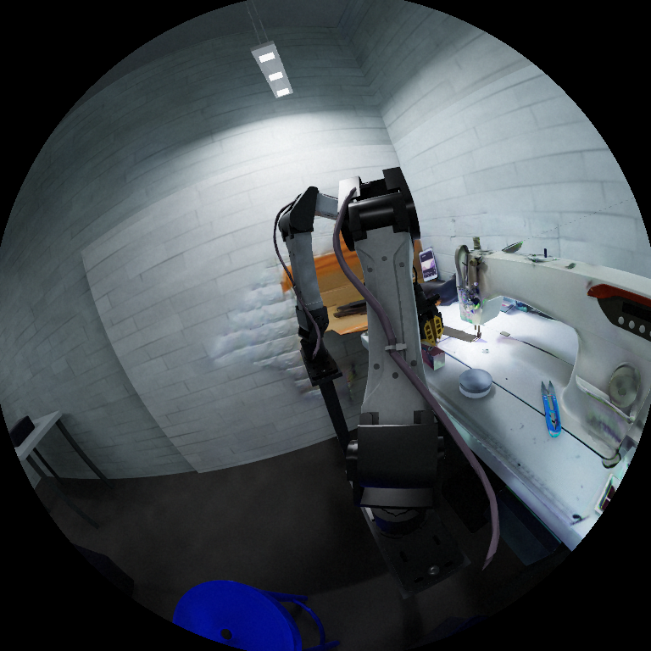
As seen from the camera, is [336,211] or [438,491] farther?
[336,211]

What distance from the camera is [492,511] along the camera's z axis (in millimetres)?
98

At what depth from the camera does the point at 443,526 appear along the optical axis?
6.63 inches

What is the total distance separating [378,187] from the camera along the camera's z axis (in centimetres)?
29.2

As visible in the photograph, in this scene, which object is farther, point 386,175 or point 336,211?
point 336,211

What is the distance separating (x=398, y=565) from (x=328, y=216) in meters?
0.699

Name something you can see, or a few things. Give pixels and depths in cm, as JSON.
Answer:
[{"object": "white smartphone", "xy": [425, 256], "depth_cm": 103.1}, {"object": "blue thread snips", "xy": [548, 414], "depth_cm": 22.9}]

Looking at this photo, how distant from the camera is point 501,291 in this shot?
1.142 ft

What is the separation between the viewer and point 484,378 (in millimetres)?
353

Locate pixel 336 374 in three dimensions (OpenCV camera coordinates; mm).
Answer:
(26, 119, 555)

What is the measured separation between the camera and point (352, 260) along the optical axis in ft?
3.263

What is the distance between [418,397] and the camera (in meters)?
0.168

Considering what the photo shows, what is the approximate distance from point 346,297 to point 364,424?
865 mm

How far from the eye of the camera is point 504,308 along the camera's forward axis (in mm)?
596

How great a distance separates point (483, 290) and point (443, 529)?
16.84 inches

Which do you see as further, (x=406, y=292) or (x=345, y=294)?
(x=345, y=294)

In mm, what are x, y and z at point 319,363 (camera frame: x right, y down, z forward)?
(-15, 100, 606)

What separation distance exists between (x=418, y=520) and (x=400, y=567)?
6.1cm
